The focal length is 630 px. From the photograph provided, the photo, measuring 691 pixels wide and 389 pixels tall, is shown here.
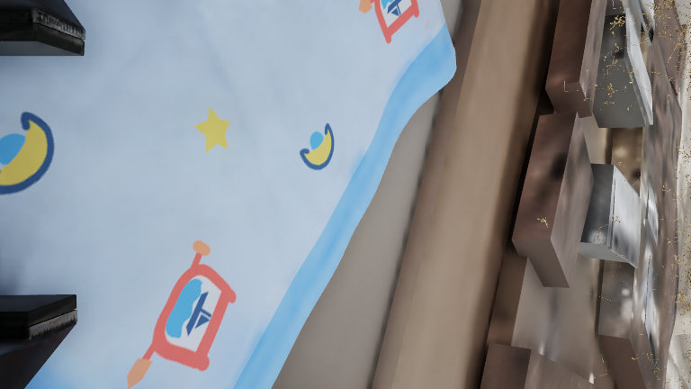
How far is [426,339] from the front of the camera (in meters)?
0.31

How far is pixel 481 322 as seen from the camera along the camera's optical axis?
0.35 m

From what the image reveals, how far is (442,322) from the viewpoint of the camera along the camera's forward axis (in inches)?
12.58

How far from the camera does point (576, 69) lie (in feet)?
1.26

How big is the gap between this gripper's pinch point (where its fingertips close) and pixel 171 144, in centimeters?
4.5

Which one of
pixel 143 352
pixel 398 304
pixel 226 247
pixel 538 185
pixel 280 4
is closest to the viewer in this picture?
pixel 143 352

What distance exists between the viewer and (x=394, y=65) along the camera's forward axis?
28.9 cm

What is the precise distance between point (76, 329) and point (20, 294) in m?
0.02

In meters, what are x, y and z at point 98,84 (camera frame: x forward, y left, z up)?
(0.178, 0.069, 0.031)

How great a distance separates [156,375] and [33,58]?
9.8cm

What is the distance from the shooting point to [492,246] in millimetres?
365

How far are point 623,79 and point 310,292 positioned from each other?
309mm

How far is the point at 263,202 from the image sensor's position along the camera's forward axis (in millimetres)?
229

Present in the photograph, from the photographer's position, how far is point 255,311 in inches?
8.79

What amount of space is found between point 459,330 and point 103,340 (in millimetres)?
204

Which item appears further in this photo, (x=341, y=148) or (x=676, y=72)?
(x=676, y=72)

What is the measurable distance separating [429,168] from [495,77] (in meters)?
0.08

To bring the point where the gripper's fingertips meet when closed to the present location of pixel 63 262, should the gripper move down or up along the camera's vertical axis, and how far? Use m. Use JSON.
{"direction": "down", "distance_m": 0.023}

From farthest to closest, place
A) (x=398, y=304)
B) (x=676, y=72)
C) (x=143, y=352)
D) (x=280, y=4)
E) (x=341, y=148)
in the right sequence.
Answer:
(x=676, y=72)
(x=398, y=304)
(x=341, y=148)
(x=280, y=4)
(x=143, y=352)

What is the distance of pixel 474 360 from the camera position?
349 millimetres

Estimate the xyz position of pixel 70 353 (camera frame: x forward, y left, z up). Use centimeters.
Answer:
(17.1, 7.4, -4.3)

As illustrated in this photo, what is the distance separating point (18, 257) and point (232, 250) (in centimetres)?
7.1

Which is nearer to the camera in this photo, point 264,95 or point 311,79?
point 264,95

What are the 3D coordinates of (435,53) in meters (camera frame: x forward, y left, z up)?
(0.306, -0.044, 0.068)

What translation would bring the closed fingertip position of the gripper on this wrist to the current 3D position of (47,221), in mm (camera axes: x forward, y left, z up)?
(9, 3, -11)
